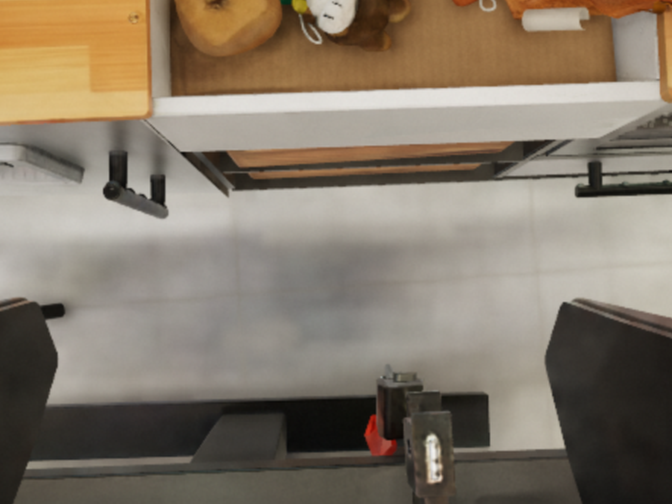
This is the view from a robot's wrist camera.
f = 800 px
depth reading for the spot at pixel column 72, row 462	1.05m
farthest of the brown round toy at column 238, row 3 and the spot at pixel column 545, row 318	The spot at pixel column 545, row 318
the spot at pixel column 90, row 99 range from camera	0.49m
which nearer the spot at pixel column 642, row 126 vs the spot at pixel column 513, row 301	The spot at pixel column 642, row 126
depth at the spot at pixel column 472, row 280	1.07m
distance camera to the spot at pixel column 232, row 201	1.07m
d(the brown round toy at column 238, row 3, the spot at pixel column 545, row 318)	0.68m
